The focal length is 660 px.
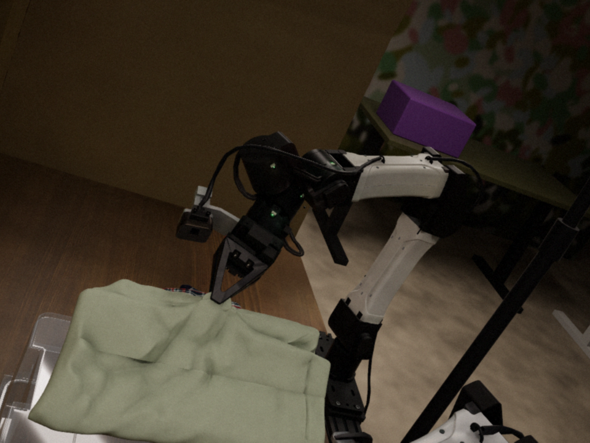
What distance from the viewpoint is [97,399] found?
751 millimetres

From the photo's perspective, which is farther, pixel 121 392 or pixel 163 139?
pixel 163 139

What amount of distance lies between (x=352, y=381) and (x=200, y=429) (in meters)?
0.499

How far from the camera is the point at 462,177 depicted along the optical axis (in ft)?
3.353

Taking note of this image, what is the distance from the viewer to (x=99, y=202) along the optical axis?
4.924ft

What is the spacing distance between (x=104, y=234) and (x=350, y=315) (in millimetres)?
562

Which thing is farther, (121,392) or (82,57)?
(82,57)

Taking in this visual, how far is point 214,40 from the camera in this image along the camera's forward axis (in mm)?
1464

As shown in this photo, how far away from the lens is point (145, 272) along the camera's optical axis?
1333mm

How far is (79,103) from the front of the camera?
4.883ft

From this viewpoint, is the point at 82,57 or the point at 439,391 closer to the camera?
the point at 439,391

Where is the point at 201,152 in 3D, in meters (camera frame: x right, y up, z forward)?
(-0.220, 0.164, 1.585)

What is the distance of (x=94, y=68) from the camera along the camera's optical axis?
1457 millimetres

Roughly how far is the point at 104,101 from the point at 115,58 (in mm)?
101

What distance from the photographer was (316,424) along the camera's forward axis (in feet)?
2.770

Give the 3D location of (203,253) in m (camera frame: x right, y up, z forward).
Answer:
(-0.203, -0.071, 1.491)

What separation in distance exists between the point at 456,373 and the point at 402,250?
9.31 inches

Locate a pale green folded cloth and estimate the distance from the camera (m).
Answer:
(214, 359), 0.828 m
